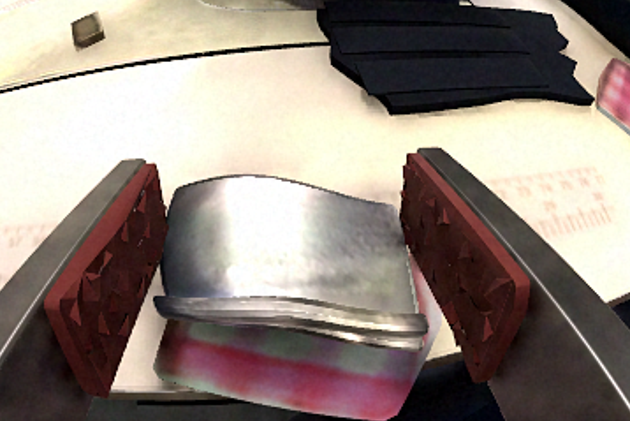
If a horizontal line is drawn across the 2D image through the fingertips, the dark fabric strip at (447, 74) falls above it.
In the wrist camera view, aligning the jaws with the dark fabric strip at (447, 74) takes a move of 6.0cm right and 1.6cm up.
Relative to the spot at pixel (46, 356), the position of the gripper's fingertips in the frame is higher.
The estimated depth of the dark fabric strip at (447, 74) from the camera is 12.6cm.
